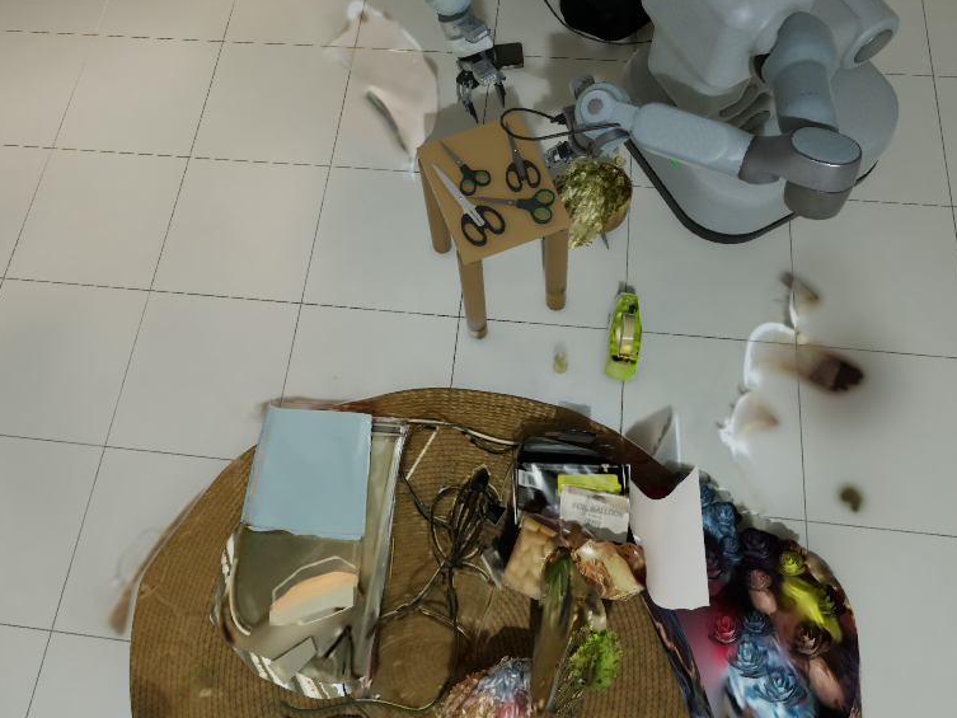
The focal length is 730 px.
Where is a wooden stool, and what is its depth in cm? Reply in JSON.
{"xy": [488, 155], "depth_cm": 159.0}
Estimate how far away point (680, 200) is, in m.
1.904
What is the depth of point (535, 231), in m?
1.516
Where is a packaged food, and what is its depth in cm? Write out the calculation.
Location: (610, 564)
Edge pixels: (570, 554), (645, 579)
Span in the image = √((645 − 570)² + (579 − 554)²) = 79 px
Real span ≈ 15.5 cm
Depth = focal length × real span / span in the image = 730 × 15.5 / 79 = 143.2 cm
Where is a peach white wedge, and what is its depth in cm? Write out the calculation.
Location: (285, 611)
Edge pixels: (269, 612), (356, 587)
Span in the image = √((356 − 269)² + (612 − 587)²) = 91 px
Real span ≈ 19.1 cm
Depth = focal length × real span / span in the image = 730 × 19.1 / 91 = 153.2 cm
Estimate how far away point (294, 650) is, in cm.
161.3
